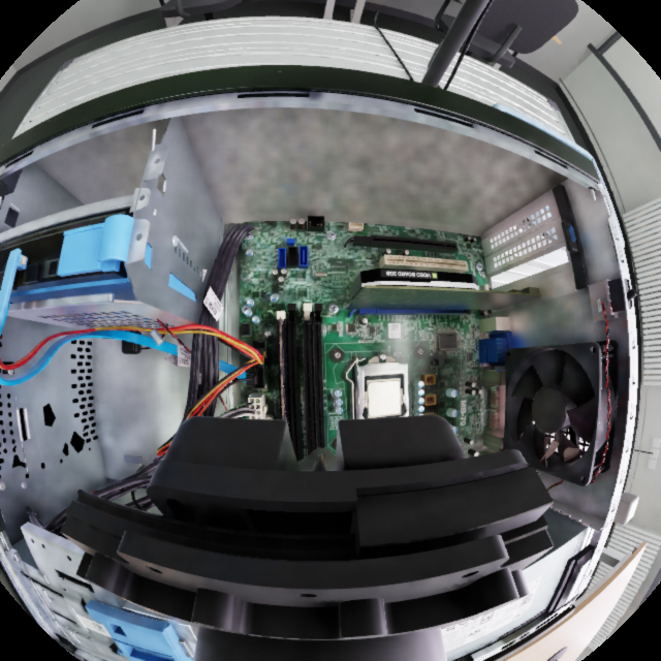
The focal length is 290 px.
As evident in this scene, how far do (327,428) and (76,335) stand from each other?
0.665ft

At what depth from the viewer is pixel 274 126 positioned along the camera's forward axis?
126 millimetres

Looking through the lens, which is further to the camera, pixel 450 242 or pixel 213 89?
pixel 450 242

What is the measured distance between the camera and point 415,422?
0.045 meters

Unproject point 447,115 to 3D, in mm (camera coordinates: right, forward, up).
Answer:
(55, 99, 100)

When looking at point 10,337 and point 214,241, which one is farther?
point 214,241

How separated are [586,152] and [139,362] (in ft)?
2.509

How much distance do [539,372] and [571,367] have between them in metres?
0.030

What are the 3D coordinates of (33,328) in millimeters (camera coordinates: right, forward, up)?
(-214, 126, 1)

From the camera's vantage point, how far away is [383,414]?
22.8 cm

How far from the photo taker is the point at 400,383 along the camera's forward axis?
0.234 metres

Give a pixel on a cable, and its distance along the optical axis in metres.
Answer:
(194, 328), 0.173 metres

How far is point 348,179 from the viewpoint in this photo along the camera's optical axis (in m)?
0.184

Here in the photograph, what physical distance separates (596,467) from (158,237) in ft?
0.927

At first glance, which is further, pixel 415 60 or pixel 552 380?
pixel 415 60

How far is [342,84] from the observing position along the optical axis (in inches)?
3.49

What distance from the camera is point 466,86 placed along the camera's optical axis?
0.332m

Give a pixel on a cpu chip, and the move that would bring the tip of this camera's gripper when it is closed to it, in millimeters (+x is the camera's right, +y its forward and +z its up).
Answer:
(379, 388), offset (45, 81, 20)

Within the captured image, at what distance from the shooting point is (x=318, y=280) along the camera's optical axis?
0.239m
